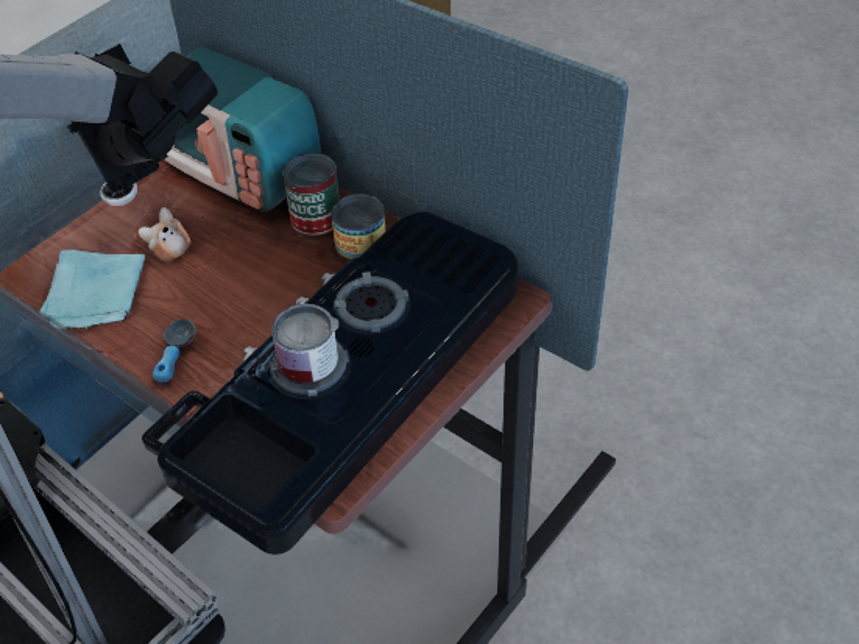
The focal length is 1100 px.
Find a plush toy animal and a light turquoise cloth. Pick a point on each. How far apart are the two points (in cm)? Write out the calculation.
Plush toy animal: pixel (164, 236), depth ≈ 137.8 cm
Light turquoise cloth: pixel (80, 281), depth ≈ 135.8 cm
Gap in the image plane ≈ 11.5 cm
Depth gap = 137.8 - 135.8 = 2.0 cm
Total distance = √(gap in the image plane² + depth gap²) = √(11.5² + 2.0²) = 11.7 cm
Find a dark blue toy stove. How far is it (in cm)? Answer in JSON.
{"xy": [239, 465], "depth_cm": 114.4}
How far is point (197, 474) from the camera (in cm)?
110.0
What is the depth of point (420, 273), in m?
1.280
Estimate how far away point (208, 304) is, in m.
1.328
